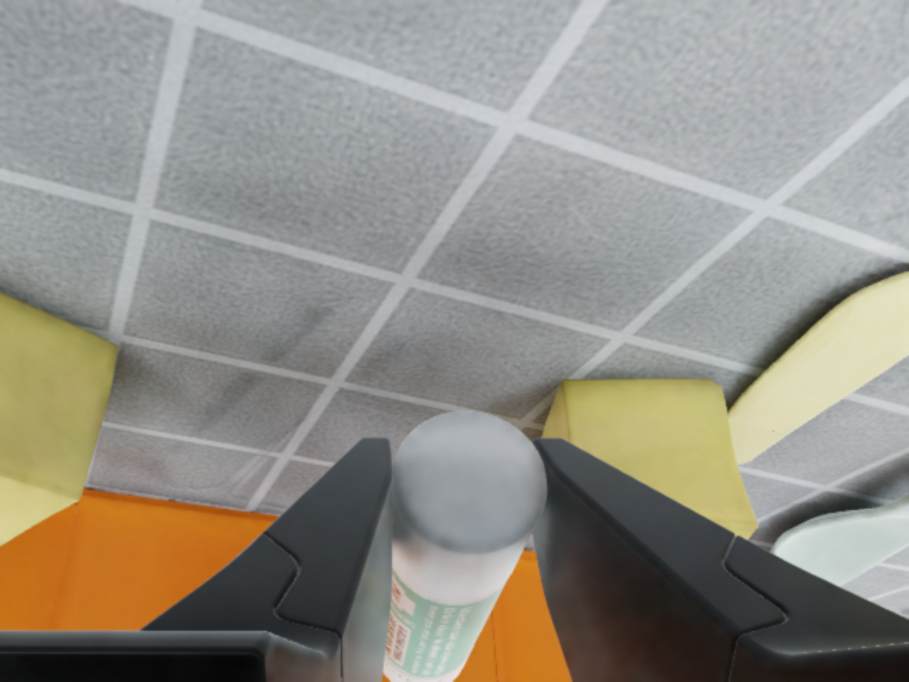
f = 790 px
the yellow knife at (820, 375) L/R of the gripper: right
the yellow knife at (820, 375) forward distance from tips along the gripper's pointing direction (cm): 5.2
